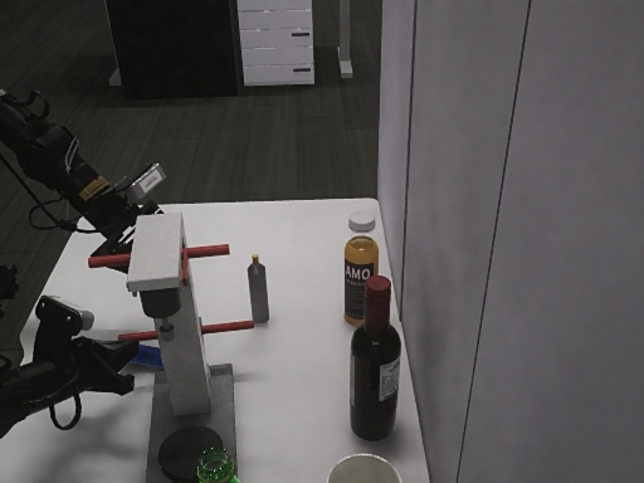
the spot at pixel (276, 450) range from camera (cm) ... 87
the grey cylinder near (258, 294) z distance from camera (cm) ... 104
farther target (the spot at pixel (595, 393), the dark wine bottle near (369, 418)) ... dark wine bottle near (369, 418)
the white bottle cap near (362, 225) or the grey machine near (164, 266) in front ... grey machine
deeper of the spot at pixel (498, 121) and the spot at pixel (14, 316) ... spot at pixel (14, 316)
